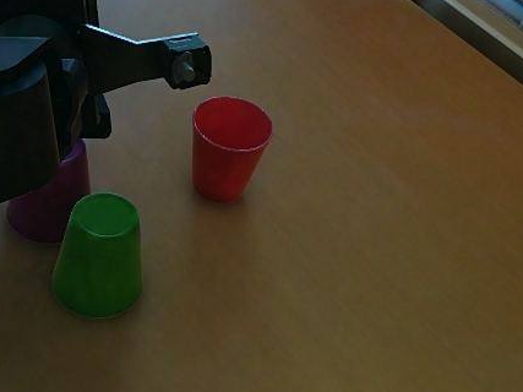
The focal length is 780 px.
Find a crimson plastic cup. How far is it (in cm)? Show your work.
Pixel: (227, 157)
Edges: (232, 97), (232, 200)
Apparent span = 200 - 97 = 103 px
Real span ≈ 10.0 cm
Distance from the camera = focal length × real span / apparent span = 780 × 10.0 / 103 = 75.7 cm
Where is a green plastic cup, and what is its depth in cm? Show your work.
Pixel: (113, 266)
Edges: (97, 192), (97, 318)
Apparent span = 318 - 192 = 126 px
Real span ≈ 10.3 cm
Distance from the camera = focal length × real span / apparent span = 780 × 10.3 / 126 = 63.8 cm
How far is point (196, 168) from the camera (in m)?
0.737
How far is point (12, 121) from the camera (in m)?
0.380
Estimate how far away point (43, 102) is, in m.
0.393
